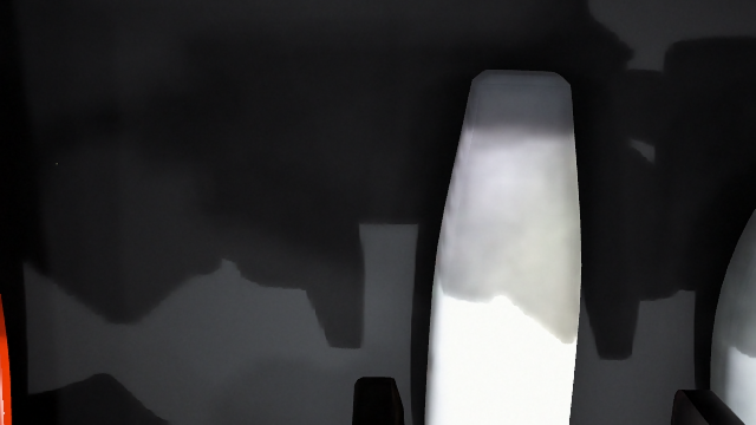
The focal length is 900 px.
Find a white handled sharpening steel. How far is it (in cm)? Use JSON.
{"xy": [513, 139], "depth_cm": 16.5}
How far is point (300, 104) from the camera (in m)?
0.18
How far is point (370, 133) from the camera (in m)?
0.18
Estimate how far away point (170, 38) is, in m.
0.18
